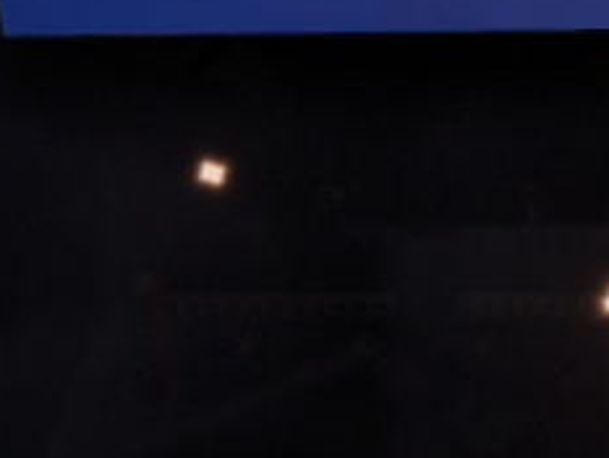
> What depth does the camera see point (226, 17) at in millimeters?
63 mm
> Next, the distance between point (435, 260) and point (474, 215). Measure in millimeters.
5 mm
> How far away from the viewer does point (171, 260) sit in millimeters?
77 mm
